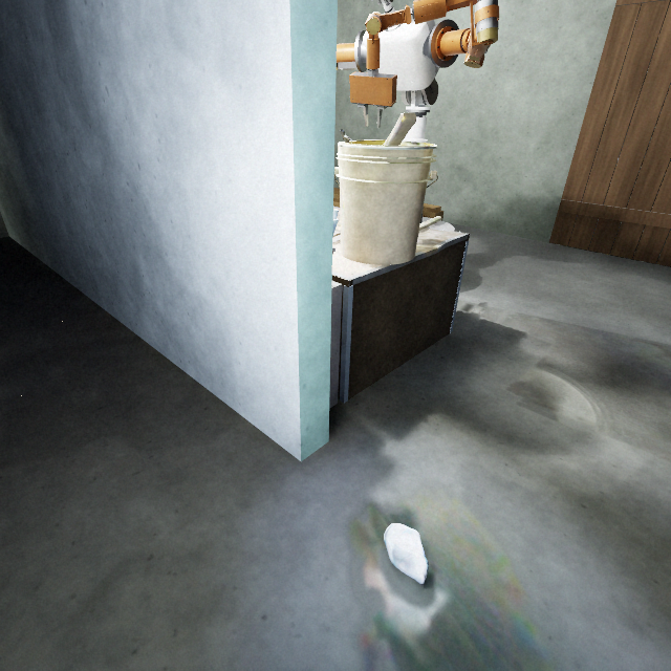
The depth of the point at (124, 193) is 1.4m.
The depth of the point at (182, 220) is 1.2m.
The depth of the point at (220, 390) is 1.4m.
The depth of the point at (430, 323) is 1.8m.
The depth of the point at (59, 20) is 1.3m.
The depth of the point at (74, 117) is 1.5m.
